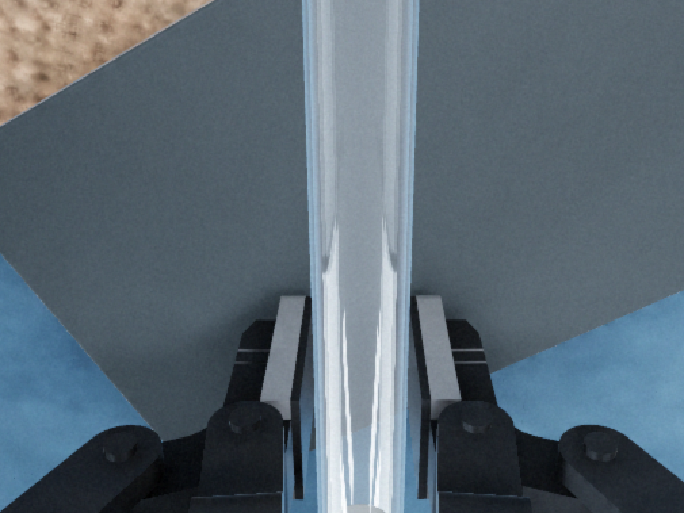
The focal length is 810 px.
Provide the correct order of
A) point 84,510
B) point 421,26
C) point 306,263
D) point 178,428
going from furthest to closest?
point 178,428 → point 306,263 → point 421,26 → point 84,510

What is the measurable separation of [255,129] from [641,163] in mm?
76

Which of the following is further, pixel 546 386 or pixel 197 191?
pixel 546 386

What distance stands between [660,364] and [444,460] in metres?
0.115

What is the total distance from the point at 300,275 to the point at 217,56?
0.049 meters

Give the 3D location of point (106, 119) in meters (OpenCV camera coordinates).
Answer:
(-0.045, -0.026, 0.156)

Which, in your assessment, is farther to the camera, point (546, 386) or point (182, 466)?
point (546, 386)

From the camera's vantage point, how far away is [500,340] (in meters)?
0.177

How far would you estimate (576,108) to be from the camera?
6.02 inches

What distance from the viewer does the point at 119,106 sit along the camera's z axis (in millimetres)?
155

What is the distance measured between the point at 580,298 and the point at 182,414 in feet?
0.307

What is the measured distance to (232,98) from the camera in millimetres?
154

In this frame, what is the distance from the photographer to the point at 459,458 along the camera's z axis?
4.77 inches

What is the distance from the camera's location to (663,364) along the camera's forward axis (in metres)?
0.213

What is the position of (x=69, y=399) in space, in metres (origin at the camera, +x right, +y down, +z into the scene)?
(-0.074, 0.039, 0.222)

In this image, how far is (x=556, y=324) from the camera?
17.5 cm

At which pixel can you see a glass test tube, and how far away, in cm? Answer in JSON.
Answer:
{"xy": [370, 383], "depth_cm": 16.0}

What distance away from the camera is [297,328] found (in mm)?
155
